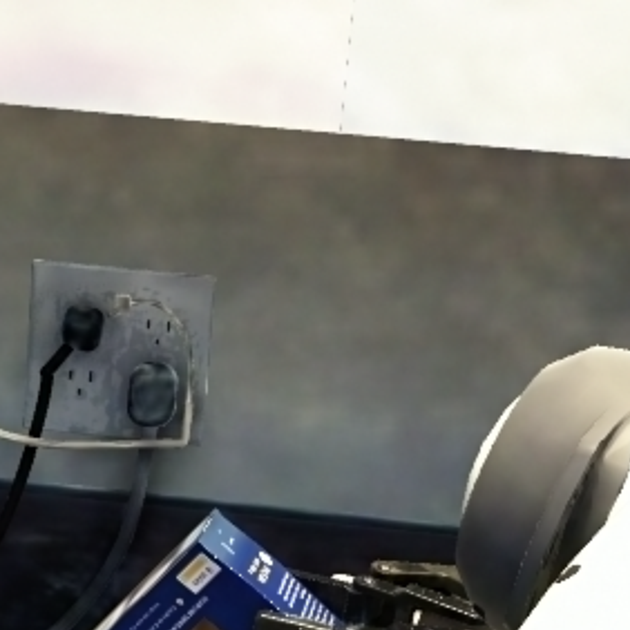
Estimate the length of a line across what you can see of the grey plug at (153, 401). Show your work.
Physical size: about 4.1 cm
Edges: (153, 361), (153, 426)
Size in the image = 426 - 361 = 65 px
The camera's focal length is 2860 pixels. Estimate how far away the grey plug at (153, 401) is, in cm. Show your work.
Distance = focal length * physical size / size in the image = 2860 * 4.1 / 65 = 180.4 cm
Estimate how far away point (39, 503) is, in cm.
184.9
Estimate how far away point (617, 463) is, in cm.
85.8
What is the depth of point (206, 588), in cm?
137.7
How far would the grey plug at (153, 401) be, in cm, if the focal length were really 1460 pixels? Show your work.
Distance = focal length * physical size / size in the image = 1460 * 4.1 / 65 = 92.1 cm
